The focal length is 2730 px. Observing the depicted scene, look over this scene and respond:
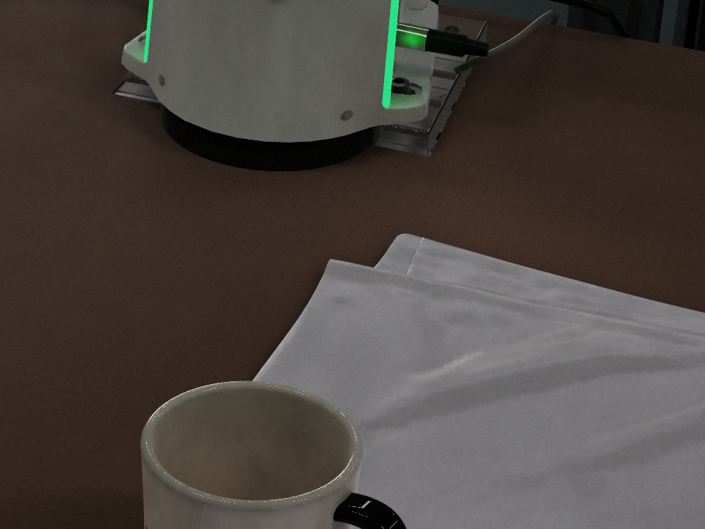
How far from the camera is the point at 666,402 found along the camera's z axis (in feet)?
4.533

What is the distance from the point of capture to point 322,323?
1.427 metres

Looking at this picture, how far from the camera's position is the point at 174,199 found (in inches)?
60.62

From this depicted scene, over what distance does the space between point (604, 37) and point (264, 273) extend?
1.243 feet

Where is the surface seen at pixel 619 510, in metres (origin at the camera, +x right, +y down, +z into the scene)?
(0.127, 0.117, 1.301)

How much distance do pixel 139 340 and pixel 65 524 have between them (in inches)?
6.46

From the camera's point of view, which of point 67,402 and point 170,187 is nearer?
point 67,402

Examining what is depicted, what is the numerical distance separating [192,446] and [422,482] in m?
0.142

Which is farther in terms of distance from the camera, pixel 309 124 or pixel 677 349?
pixel 309 124

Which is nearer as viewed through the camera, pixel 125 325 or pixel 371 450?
pixel 371 450

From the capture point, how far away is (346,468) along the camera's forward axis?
45.77 inches

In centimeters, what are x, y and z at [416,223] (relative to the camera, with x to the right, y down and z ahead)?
(3.6, -2.3, 153.2)

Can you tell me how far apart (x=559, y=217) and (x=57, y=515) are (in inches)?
15.71

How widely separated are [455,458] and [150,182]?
313 mm

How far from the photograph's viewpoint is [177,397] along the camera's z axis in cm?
120.2

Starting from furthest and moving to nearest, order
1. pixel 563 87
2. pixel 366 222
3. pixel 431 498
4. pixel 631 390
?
pixel 563 87
pixel 366 222
pixel 631 390
pixel 431 498

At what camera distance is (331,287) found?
145.5cm

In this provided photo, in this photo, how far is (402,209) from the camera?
1.545 metres

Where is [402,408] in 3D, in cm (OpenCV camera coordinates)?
(2.5, 7.2, 136.0)

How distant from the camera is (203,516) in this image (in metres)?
1.144

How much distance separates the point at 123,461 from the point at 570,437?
0.221 m

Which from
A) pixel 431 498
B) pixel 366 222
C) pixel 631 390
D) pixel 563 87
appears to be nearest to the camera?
pixel 431 498

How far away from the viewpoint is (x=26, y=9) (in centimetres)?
173.7
